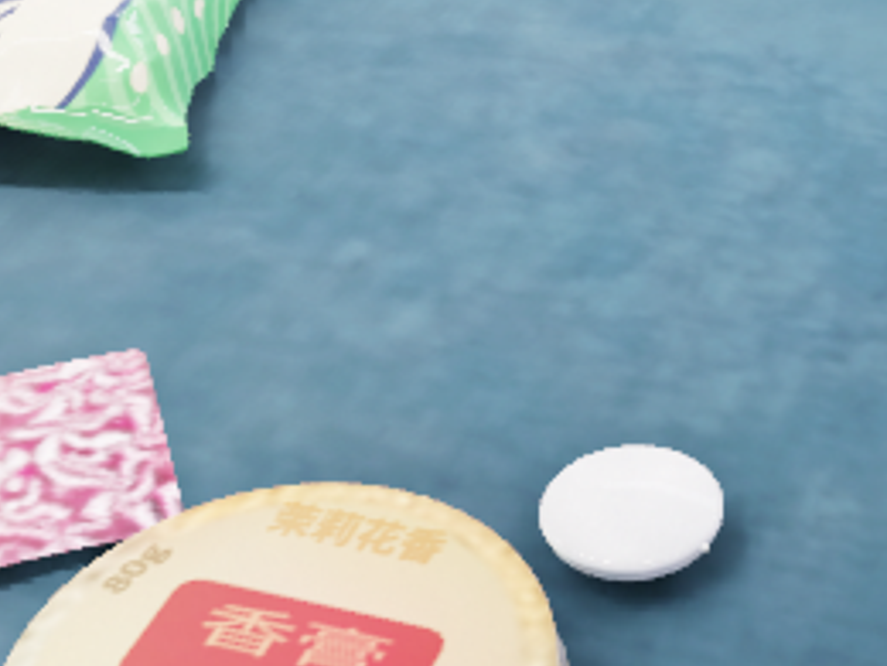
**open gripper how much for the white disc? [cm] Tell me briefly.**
Roughly 2.9 cm.

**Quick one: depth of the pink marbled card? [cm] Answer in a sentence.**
I'd estimate 28.8 cm.

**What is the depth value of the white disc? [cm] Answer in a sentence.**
The depth is 26.1 cm.

